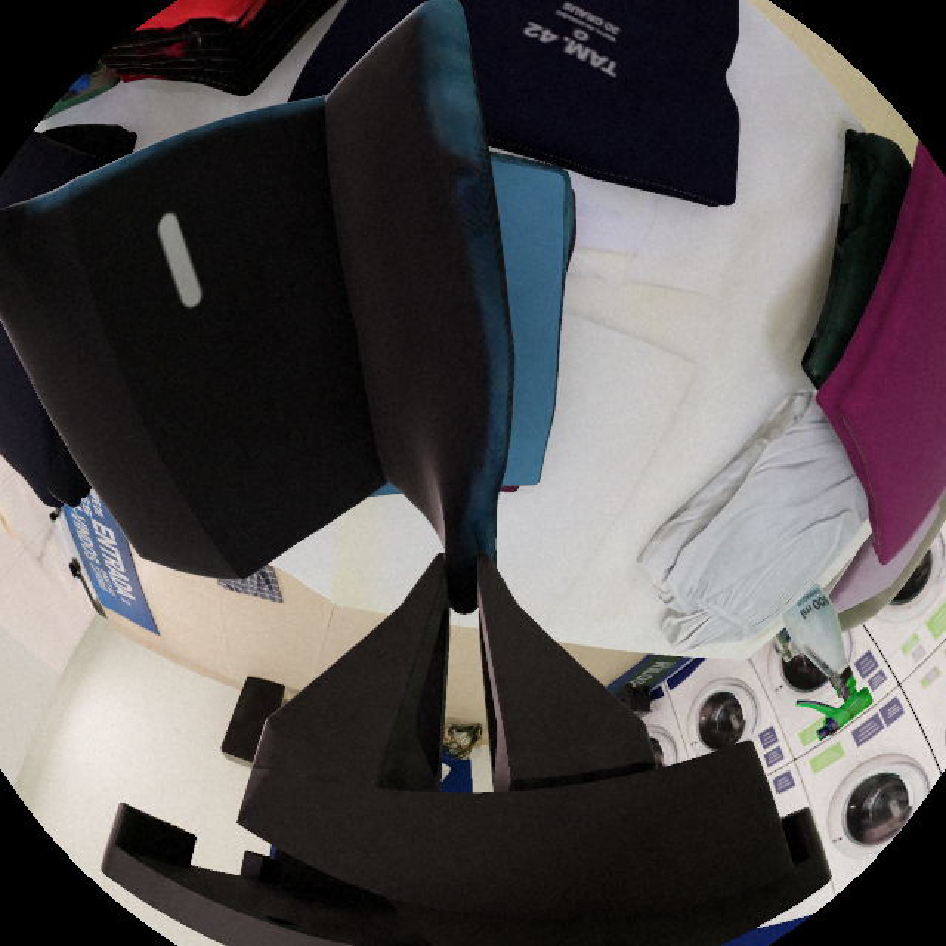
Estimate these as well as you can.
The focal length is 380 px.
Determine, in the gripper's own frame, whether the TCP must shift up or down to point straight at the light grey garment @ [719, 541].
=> Move down.
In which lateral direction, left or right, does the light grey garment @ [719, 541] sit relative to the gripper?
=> I'd say right.
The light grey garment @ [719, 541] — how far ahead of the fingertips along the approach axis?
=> I'd say 11.6 cm.
